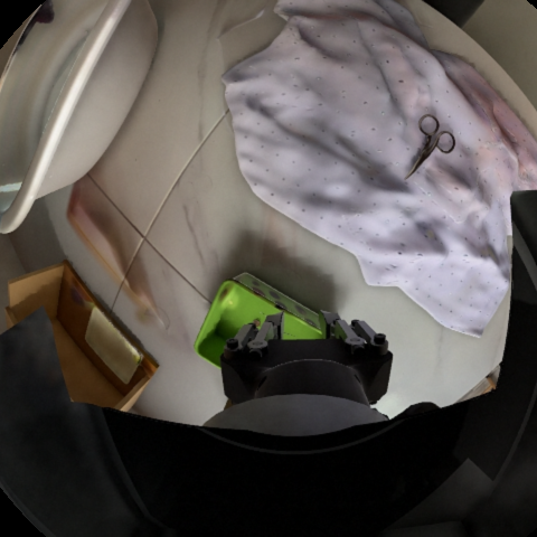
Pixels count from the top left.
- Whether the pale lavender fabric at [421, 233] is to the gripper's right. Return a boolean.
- true
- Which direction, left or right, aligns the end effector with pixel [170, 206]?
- left
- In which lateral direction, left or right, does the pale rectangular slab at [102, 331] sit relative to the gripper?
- left
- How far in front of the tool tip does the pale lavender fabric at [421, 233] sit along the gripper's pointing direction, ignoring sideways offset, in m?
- 0.01 m
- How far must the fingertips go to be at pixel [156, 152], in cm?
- 29 cm
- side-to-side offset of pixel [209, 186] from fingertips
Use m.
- left 0.11 m
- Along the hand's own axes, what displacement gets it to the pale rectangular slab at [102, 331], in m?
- left 0.38 m, down 0.10 m and forward 0.12 m
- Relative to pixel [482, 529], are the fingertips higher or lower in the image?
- higher
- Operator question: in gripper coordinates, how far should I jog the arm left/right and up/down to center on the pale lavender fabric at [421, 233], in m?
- right 0.13 m and up 0.08 m
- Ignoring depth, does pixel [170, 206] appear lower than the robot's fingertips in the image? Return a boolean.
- false
